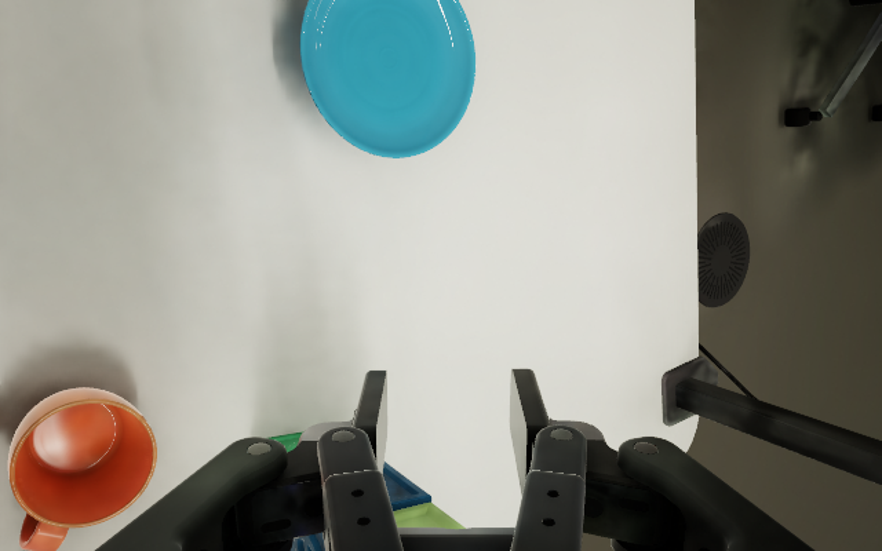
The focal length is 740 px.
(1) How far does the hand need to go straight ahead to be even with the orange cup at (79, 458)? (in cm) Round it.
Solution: Around 12 cm
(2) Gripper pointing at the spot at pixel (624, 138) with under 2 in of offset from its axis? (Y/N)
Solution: N
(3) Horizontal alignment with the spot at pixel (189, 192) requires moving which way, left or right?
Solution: Left
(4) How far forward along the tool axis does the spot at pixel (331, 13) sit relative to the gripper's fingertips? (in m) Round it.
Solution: Around 0.17 m
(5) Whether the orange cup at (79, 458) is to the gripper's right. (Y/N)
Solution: N
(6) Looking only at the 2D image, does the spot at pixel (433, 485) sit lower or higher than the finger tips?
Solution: Lower
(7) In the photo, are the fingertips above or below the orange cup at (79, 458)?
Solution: Above
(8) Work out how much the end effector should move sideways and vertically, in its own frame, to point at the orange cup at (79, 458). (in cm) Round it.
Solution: Left: 18 cm, down: 9 cm
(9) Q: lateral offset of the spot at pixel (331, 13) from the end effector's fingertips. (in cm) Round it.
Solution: Left: 5 cm
